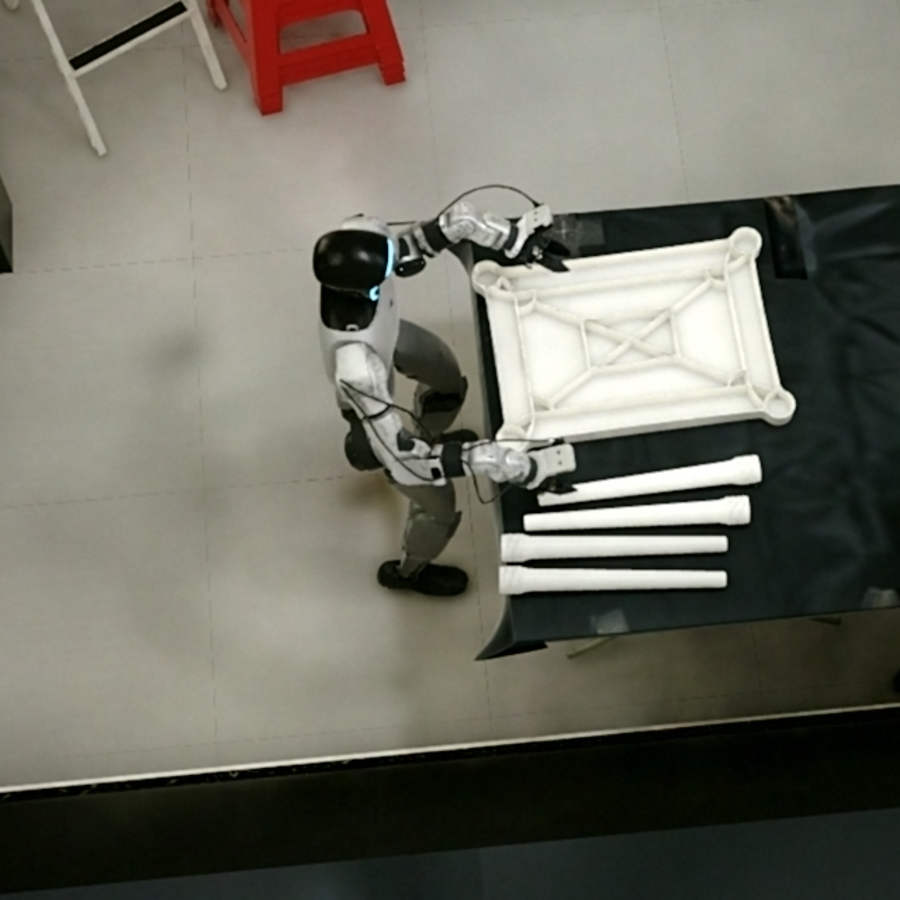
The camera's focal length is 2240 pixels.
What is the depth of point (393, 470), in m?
4.138
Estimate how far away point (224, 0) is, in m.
5.424
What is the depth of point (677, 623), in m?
4.232
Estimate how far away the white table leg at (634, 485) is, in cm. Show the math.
Actual size ≈ 42.8 cm
Edge pixels: (538, 499), (759, 468)
Size in pixels = √((759 − 538)² + (499 − 468)²) = 223 px
Depth = focal length × actual size ÷ size in pixels = 2240 × 42.8 ÷ 223 = 429.9 cm
